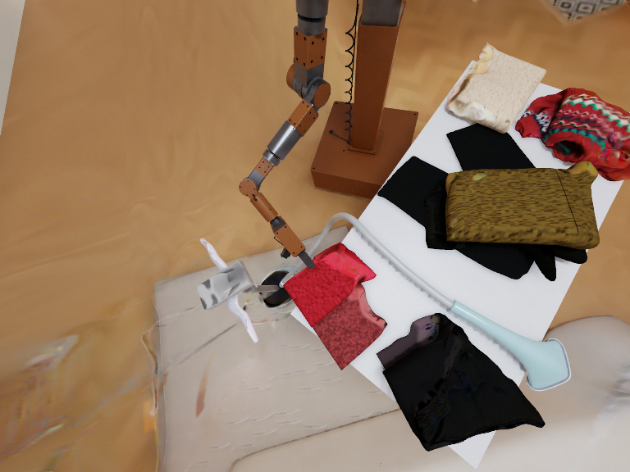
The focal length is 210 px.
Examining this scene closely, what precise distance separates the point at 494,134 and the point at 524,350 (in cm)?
68.1

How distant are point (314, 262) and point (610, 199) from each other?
0.925 m

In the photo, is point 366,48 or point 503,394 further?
point 366,48

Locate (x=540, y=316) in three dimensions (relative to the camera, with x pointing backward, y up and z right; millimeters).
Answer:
(-588, -225, 629)

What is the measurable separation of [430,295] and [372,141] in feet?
3.060

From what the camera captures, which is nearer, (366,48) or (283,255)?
(283,255)

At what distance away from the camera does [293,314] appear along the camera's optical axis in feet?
2.216

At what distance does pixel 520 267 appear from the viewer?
2.018 feet

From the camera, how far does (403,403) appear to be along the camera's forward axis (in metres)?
0.500

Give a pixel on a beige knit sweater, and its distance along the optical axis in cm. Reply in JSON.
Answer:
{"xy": [491, 83], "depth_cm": 73.9}

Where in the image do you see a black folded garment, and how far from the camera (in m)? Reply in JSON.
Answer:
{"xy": [461, 395], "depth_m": 0.499}

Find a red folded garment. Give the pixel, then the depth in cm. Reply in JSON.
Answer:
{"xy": [319, 297], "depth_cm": 64.3}

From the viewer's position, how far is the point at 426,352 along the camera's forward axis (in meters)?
0.528

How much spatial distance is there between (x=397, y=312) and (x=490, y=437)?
0.357 meters

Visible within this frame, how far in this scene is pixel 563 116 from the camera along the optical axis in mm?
667

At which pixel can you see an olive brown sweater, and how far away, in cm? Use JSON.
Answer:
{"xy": [472, 206], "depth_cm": 57.1}

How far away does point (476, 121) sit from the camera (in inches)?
29.25

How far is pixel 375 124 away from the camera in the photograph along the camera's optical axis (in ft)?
3.605

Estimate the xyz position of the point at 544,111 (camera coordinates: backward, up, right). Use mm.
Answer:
(-723, 429, 786)

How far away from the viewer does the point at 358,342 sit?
61.1 centimetres

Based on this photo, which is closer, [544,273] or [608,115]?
[544,273]
